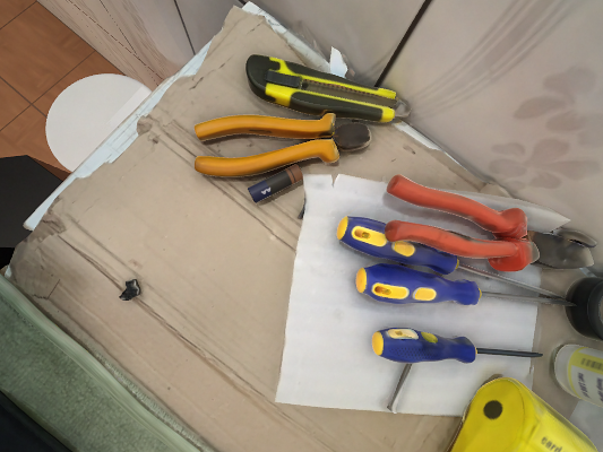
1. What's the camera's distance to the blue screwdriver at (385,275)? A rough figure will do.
0.21 m
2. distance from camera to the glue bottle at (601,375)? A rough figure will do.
0.21 m
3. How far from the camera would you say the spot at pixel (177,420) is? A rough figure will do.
0.22 m
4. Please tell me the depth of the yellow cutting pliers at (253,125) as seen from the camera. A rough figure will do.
0.23 m
